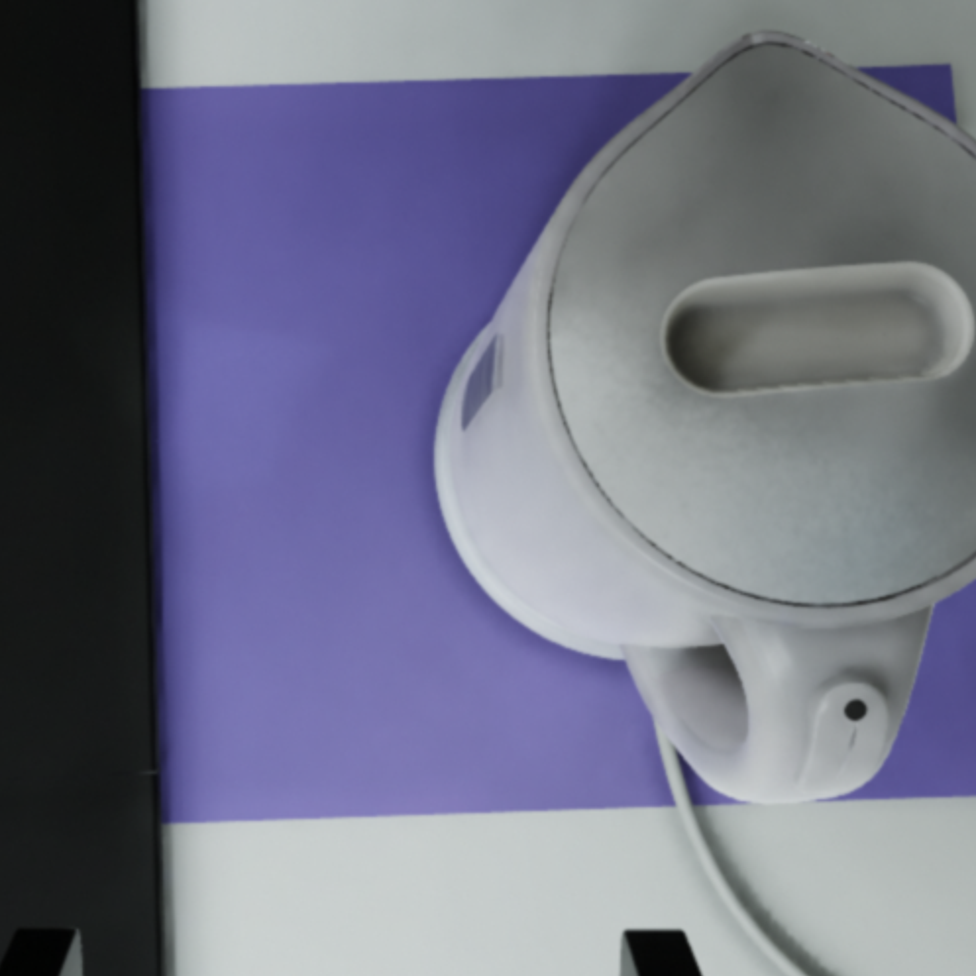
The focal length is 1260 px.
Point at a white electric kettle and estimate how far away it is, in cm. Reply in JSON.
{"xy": [696, 338], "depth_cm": 27.2}
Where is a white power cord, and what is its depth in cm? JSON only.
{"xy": [702, 851], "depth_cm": 41.8}
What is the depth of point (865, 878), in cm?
42.7
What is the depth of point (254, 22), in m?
0.47
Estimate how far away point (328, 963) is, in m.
0.42
